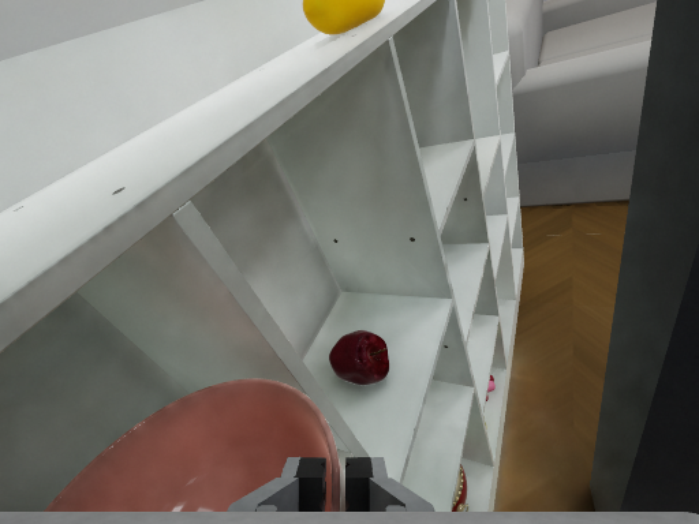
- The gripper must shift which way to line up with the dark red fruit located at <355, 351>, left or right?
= right
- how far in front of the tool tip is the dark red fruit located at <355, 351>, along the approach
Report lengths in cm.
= 29.8
